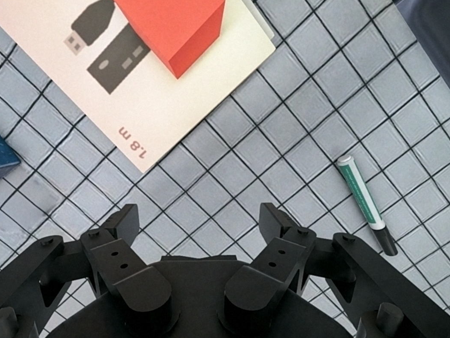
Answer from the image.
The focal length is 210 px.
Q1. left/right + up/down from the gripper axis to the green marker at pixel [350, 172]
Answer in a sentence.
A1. To center the green marker at pixel [350, 172] on the tool axis, the gripper moves 170 mm to the right and 10 mm up.

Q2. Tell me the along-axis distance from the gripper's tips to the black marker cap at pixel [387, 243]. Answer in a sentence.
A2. Only counting the approach direction, the black marker cap at pixel [387, 243] is forward of the fingertip plane by 81 mm.

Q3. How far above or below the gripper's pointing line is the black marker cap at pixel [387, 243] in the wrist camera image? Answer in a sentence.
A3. Seen from the wrist camera, the black marker cap at pixel [387, 243] sits off the gripper axis vertically, at 79 mm down.

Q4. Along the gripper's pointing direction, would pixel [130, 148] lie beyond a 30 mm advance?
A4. Yes

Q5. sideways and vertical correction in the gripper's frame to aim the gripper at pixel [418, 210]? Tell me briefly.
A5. Shift 274 mm to the right and 43 mm down.

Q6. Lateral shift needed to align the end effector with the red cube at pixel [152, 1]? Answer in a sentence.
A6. Measured left/right from the fingertips, the red cube at pixel [152, 1] sits 28 mm to the left.

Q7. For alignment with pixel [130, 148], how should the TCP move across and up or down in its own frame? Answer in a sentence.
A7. Getting the TCP in line with pixel [130, 148] takes 64 mm to the left and 40 mm up.

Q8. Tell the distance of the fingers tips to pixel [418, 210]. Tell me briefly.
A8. Right now, pixel [418, 210] is 294 mm from the gripper tips.

